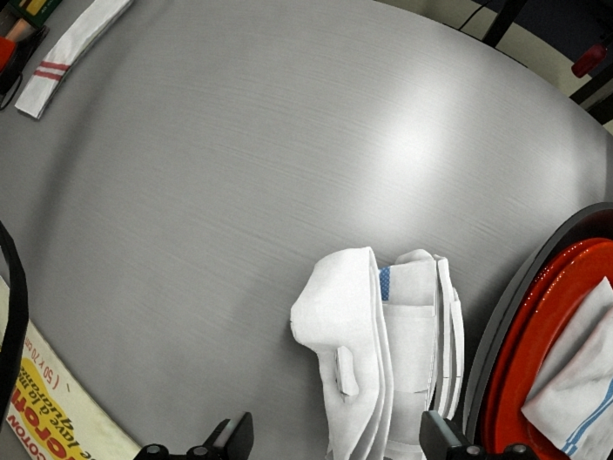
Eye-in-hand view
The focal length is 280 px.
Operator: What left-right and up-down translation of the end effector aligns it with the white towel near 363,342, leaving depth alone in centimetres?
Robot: Right 1.5 centimeters; up 4.1 centimeters.
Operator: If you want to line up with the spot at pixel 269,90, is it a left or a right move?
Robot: Left.
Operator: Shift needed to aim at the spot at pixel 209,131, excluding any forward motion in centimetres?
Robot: Left 11.1 centimeters; up 20.0 centimeters.
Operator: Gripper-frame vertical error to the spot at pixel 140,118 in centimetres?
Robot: Up 23.0 centimeters.
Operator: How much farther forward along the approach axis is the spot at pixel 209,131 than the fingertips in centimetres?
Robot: 7.2 centimeters.
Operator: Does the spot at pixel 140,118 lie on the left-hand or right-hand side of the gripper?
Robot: Left.
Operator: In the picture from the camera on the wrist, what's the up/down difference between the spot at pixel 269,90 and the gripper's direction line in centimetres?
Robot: Up 23.8 centimeters.
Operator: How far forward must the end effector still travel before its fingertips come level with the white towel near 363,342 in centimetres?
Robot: 1.2 centimeters.
